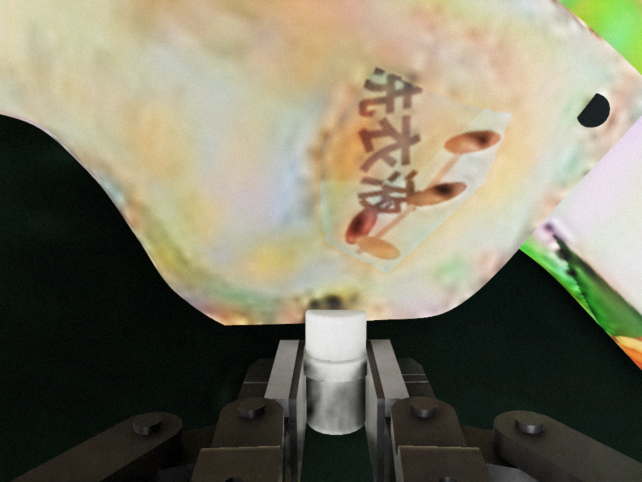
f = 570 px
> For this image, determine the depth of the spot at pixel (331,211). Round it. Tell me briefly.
5 in or so.
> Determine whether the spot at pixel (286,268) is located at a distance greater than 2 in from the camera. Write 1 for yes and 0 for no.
1
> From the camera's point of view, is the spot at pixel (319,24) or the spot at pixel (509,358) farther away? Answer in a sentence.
It's the spot at pixel (509,358).
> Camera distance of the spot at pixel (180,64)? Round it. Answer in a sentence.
It's roughly 5 in from the lens.
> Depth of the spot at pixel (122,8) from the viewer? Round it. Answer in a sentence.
It's 5 in away.
